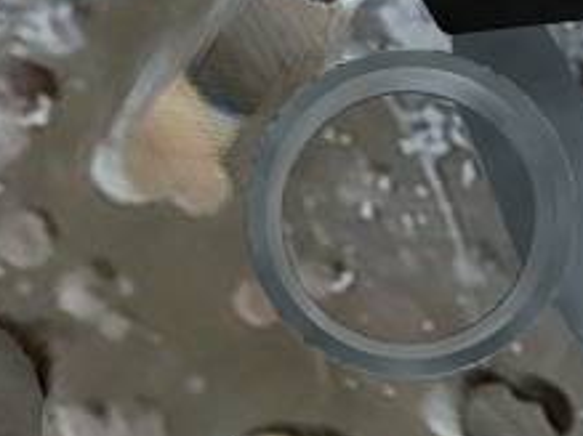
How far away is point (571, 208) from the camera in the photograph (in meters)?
0.12

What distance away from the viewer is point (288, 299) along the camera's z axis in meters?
0.13

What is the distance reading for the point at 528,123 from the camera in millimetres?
126

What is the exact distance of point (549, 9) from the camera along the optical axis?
0.13 m

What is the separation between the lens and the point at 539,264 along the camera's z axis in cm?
13.2

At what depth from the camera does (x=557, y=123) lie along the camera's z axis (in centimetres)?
14.3

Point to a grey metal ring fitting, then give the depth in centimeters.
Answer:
[571,227], 12.5 centimeters

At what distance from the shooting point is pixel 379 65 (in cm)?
12.7

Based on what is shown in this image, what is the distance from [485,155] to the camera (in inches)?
5.67
